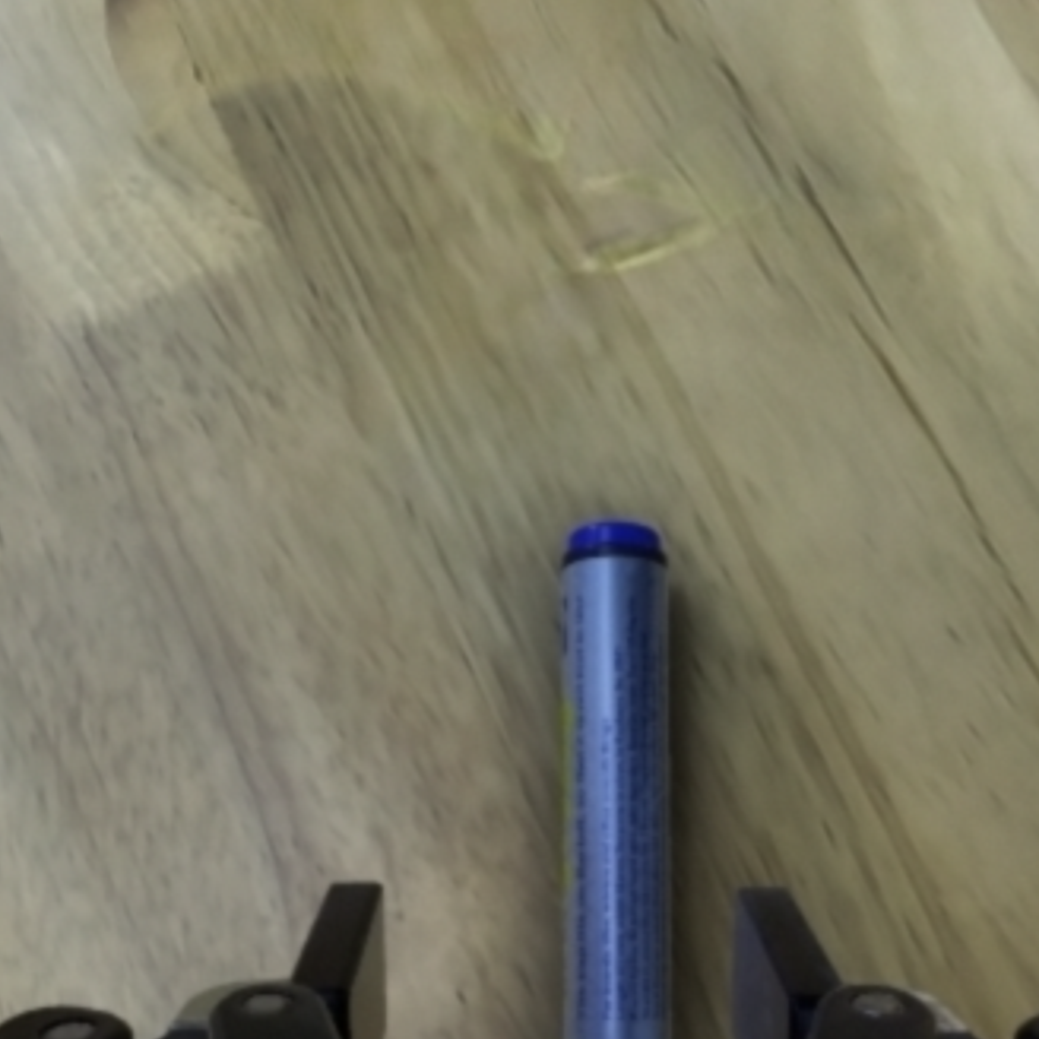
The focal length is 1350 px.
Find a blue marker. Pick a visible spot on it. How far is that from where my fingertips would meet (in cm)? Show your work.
Where the fingertips would meet: at (560, 947), depth ≈ 18.6 cm
Blue marker: at (612, 574), depth ≈ 23.1 cm
Ahead = object depth − fingertip depth = 23.1 − 18.6 = 4.5 cm
Right of the fingertips ≈ 1.0 cm
Down from the fingertips ≈ -5.4 cm
Distance = √(ahead² + right² + down²) = √(4.5² + 1.0² + (-5.4)²) = 7.1 cm
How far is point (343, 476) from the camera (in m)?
0.257
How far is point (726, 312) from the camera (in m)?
0.264
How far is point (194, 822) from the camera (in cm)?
24.1
